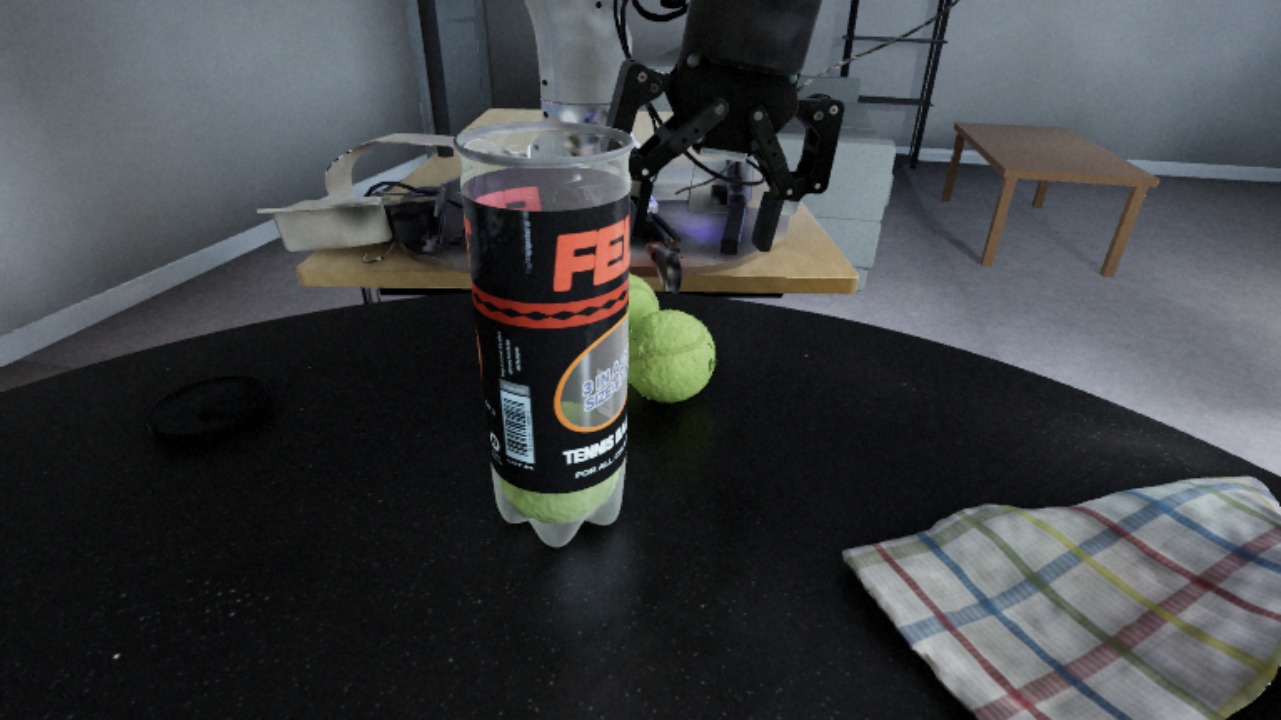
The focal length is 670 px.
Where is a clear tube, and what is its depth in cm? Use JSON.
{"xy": [561, 360], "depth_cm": 30.2}
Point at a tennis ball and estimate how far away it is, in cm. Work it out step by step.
Location: (684, 365)
Endpoints: (672, 310), (672, 402)
Size in pixels = 402 − 310 = 92 px
True size ≈ 6.6 cm
Distance = focal length × true size ÷ size in pixels = 670 × 6.6 ÷ 92 = 48.1 cm
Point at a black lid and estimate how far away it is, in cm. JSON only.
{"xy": [205, 412], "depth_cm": 46.5}
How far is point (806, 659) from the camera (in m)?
0.310
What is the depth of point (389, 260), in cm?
81.9
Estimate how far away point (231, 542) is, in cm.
36.9
